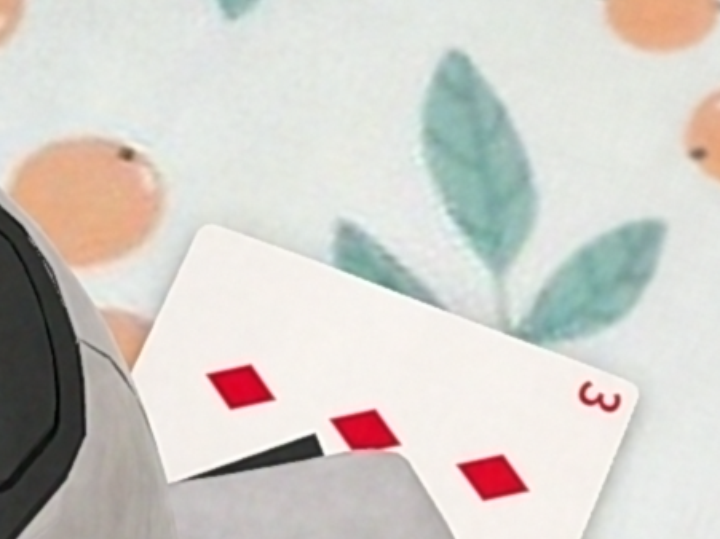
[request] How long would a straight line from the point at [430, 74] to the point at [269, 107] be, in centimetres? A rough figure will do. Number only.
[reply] 3
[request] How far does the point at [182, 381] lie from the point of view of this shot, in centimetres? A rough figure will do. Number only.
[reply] 87
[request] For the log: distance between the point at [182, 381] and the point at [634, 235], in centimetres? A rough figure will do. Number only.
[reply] 9
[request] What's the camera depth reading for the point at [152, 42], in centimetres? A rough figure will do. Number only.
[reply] 90
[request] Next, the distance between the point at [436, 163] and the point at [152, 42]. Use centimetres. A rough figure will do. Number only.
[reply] 6
